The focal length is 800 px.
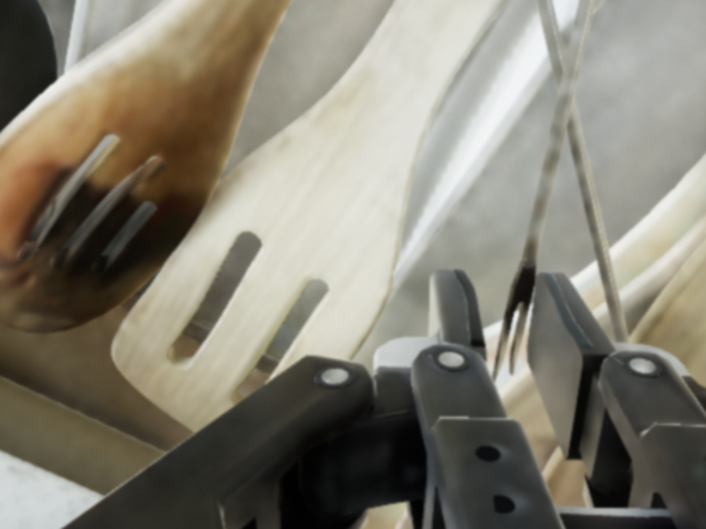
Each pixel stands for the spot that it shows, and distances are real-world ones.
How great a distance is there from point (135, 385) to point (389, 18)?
0.441 ft

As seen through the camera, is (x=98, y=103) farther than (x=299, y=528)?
Yes

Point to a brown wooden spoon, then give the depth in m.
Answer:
(131, 83), 0.176 m

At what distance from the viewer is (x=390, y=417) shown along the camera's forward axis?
0.12 metres

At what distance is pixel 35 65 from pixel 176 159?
0.04 meters

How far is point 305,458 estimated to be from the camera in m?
0.12

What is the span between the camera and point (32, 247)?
8.49 inches

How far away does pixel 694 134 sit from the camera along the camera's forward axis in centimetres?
20.1

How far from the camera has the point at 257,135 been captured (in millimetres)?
235

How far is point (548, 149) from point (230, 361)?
0.375 ft

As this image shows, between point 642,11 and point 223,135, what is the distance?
10.2 cm

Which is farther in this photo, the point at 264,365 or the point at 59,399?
the point at 59,399

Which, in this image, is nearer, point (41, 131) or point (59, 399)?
point (41, 131)

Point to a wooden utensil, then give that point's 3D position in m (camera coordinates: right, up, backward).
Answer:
[312, 205], at (-0.010, 0.015, -0.198)

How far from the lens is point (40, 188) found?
19.8cm

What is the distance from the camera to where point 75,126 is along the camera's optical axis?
0.608ft

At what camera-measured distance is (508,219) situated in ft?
0.77

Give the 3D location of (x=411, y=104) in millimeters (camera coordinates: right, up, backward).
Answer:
(13, 36, -177)

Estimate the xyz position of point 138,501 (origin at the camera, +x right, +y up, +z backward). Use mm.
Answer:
(-25, -27, -95)
